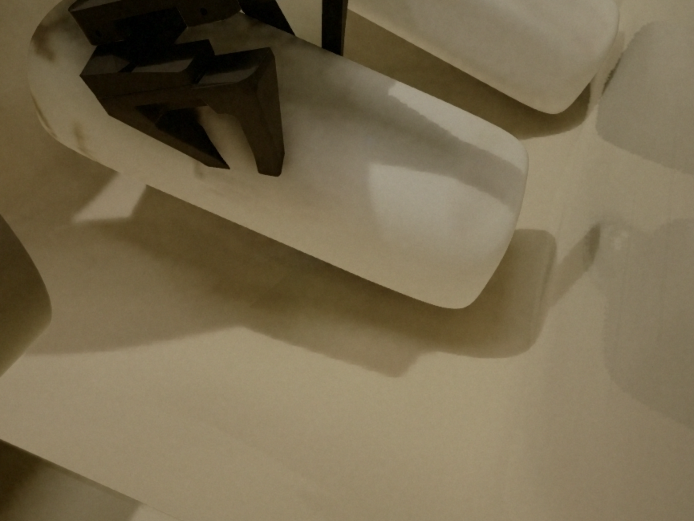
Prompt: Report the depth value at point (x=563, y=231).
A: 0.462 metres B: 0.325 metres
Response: B

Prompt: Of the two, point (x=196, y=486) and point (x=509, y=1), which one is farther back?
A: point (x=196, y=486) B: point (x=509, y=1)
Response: B

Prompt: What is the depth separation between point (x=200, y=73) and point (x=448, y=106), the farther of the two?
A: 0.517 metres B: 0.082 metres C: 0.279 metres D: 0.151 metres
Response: B

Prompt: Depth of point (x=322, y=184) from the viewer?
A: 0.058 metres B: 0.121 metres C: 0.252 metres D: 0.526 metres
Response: C

